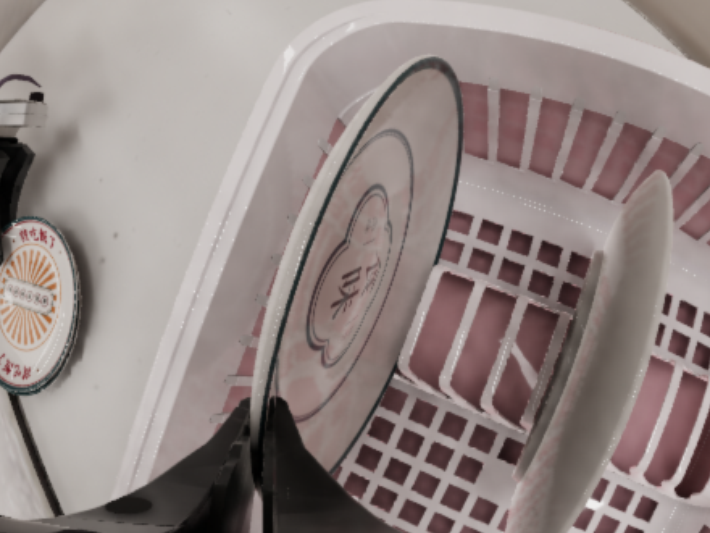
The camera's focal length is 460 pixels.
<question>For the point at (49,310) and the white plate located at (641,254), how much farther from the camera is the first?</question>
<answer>approximately 25.5 centimetres</answer>
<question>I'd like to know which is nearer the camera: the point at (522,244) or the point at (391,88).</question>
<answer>the point at (391,88)</answer>
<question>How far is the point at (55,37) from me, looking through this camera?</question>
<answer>approximately 50.9 centimetres</answer>
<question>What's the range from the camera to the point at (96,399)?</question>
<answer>approximately 35.3 centimetres</answer>
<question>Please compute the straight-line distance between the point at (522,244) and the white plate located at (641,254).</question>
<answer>approximately 17.7 centimetres</answer>
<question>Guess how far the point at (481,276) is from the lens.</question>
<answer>approximately 27.6 centimetres</answer>
